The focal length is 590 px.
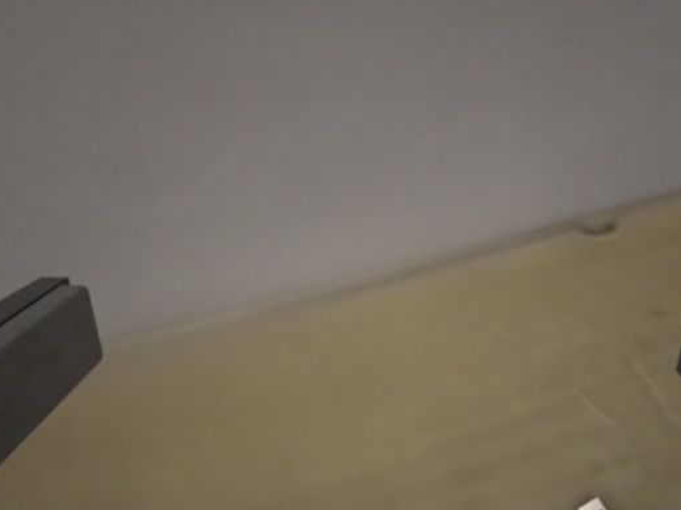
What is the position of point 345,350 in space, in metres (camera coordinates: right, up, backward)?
(0.003, -0.052, -0.308)

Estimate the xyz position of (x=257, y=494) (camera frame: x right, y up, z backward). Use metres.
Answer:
(-0.039, -0.115, -0.274)

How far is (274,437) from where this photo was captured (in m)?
0.287

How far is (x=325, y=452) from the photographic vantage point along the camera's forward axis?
0.282 metres

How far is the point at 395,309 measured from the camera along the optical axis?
318 millimetres

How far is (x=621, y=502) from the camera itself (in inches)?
10.22

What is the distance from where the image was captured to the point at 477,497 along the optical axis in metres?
0.266

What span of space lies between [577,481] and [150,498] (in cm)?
20.4

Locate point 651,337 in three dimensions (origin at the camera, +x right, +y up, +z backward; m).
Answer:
(0.166, -0.045, -0.301)

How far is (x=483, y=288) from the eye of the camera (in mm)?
322

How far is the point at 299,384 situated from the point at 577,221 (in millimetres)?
184

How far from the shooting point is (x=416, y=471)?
0.274 metres

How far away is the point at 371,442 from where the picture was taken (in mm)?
283

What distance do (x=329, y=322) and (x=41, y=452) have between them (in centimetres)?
15.5

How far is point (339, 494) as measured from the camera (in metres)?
0.271
